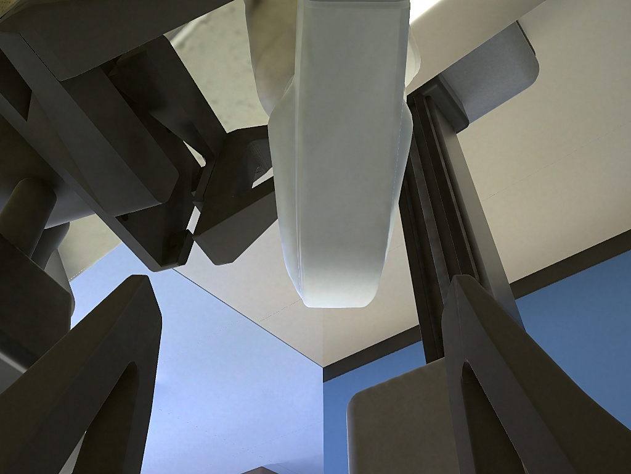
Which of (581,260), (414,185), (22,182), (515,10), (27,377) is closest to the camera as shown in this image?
(27,377)

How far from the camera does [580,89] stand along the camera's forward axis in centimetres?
123.5

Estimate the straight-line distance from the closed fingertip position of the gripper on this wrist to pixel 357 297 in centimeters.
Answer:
1.8

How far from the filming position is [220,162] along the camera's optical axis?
0.716 ft

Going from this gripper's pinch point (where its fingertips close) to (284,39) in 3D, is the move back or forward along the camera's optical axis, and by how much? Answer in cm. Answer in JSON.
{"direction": "forward", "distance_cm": 3.8}

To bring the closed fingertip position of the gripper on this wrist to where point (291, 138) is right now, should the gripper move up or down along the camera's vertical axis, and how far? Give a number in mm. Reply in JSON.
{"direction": "up", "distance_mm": 29}

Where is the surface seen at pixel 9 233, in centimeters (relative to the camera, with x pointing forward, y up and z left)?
(16.0, 0.1, 9.6)

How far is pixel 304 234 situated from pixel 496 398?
42 millimetres

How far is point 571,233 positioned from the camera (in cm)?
156.7

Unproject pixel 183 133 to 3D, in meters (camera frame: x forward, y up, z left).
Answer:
(0.213, 0.043, 0.055)

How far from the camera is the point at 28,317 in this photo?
0.446ft

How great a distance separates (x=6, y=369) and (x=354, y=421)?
0.38 m

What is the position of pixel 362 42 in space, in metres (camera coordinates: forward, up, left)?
(0.069, 0.026, -0.006)

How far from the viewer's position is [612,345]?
139.7 cm

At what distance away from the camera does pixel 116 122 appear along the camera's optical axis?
0.17 metres

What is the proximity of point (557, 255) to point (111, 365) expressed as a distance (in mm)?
1753

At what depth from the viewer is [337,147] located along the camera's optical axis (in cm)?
8.1

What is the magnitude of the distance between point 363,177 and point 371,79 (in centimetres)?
1.8

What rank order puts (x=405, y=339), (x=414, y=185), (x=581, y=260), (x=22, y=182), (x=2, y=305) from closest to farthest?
(x=2, y=305) → (x=22, y=182) → (x=414, y=185) → (x=581, y=260) → (x=405, y=339)

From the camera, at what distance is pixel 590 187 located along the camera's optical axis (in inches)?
56.77

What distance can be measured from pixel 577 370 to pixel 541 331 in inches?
6.38

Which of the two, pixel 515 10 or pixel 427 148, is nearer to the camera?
pixel 515 10

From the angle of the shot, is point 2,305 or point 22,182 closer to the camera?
point 2,305

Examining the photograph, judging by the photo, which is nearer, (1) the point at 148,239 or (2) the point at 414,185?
(1) the point at 148,239

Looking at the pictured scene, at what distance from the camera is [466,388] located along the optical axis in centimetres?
8.6

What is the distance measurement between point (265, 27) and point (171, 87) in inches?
2.93

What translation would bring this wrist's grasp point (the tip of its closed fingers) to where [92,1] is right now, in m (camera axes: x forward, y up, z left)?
(0.038, 0.073, 0.056)
